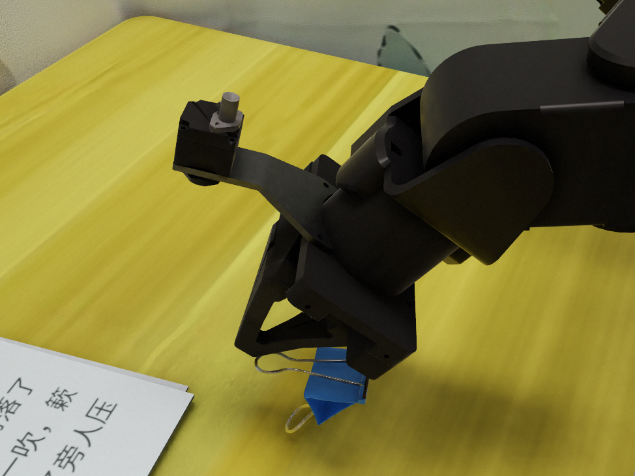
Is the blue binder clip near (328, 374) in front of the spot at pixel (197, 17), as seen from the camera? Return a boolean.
True
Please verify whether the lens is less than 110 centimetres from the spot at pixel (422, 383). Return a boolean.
True
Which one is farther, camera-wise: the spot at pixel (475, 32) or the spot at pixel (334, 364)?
spot at pixel (475, 32)
